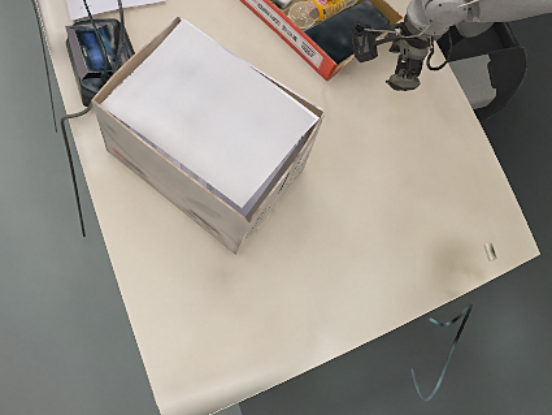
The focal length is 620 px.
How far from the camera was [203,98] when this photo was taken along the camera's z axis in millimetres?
1035

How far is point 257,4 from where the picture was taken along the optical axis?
4.416 ft

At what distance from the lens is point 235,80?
41.09 inches

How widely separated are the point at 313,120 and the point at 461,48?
1337mm

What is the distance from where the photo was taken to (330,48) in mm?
1321

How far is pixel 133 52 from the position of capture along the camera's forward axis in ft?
4.21

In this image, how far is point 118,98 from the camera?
1.02 m

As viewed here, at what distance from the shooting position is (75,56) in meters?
1.21

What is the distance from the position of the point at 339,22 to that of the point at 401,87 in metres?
0.25

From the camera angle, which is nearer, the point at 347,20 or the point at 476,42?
the point at 347,20

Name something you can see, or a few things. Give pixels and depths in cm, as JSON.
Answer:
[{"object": "juice bottle", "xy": [337, 1], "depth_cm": 135.9}]

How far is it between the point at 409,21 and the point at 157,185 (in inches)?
21.50

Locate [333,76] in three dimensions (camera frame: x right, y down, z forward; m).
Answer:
(0.126, -0.285, 1.338)

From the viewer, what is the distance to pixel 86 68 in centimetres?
118.4

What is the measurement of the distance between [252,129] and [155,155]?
16.5 centimetres

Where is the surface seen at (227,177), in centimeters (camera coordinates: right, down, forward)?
(-7.7, -4.8, 100.2)

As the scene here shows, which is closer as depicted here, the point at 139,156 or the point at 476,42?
the point at 139,156

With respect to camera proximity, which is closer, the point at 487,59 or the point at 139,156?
the point at 139,156
